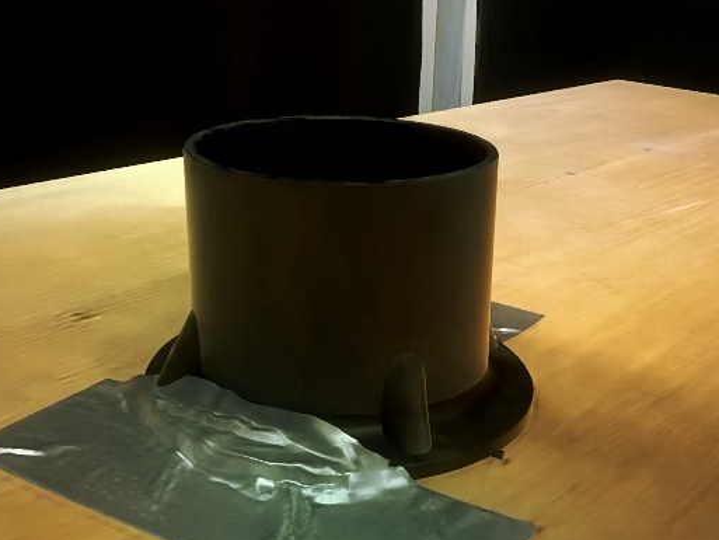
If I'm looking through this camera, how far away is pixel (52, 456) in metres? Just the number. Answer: 0.239
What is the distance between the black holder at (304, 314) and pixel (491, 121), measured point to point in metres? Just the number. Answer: 0.437
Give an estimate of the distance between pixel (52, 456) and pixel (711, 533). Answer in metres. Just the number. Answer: 0.148
